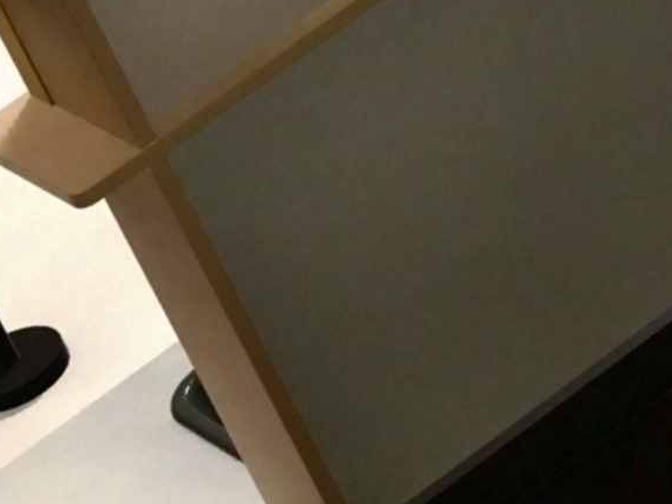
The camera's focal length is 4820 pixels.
Which has more distance from the camera: the spot at (397, 434) or the spot at (555, 491)?
a) the spot at (397, 434)
b) the spot at (555, 491)
Answer:
a
How long would a straight line from the spot at (221, 34) to the spot at (8, 360) be?
a) 1.41 m
b) 0.68 m
c) 0.98 m
Answer:
b
checking depth order, the spot at (368, 67) or the spot at (8, 360) nearer the camera?
a) the spot at (368, 67)
b) the spot at (8, 360)
Answer:
a
How far do you reckon the spot at (302, 306) is from the spot at (262, 388)?
a) 0.08 m
b) 0.05 m
Answer:
b
Give the depth of the spot at (262, 388) relative to the camera.
a) 2.35 m
b) 1.21 m
Answer:
a
Estimate the distance that separates the spot at (397, 434) and the spot at (368, 67).
a) 0.09 m
b) 0.04 m
c) 0.19 m
d) 0.02 m
Answer:
c
Give me the depth of the spot at (221, 34).
a) 2.29 m
b) 1.25 m
Answer:
a
Find the depth of the spot at (302, 306).
a) 1.09 m
b) 5.15 m
c) 2.37 m
Answer:
c
